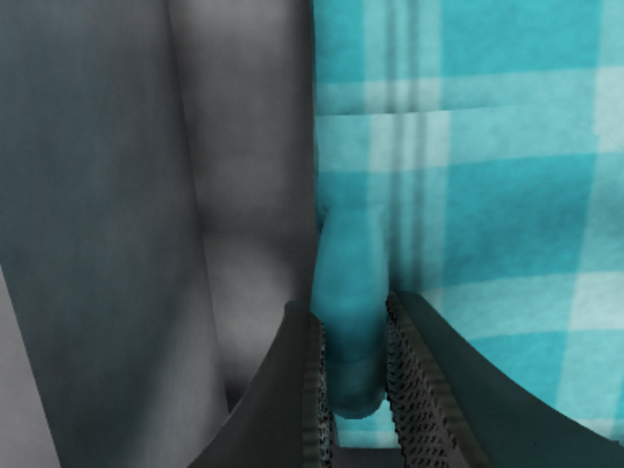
**Question:** Which is further into the scene, the spot at (619, 228) or the spot at (80, 439)?
Options: the spot at (619, 228) | the spot at (80, 439)
**Answer:** the spot at (619, 228)

**Question:** Check: the spot at (411, 158) nearer than 3 inches to camera?
Options: No | Yes
**Answer:** No

**Question:** Give me the depth of the spot at (320, 106).
Options: 5 inches | 17 inches | 2 inches | 9 inches
**Answer:** 5 inches

**Question:** what is distance between the spot at (59, 160) and the spot at (411, 158)
Options: 4 inches | 2 inches
**Answer:** 2 inches

**Question:** How far is the spot at (535, 153) from where the picture was taken?
Options: 7 inches | 5 inches
**Answer:** 5 inches

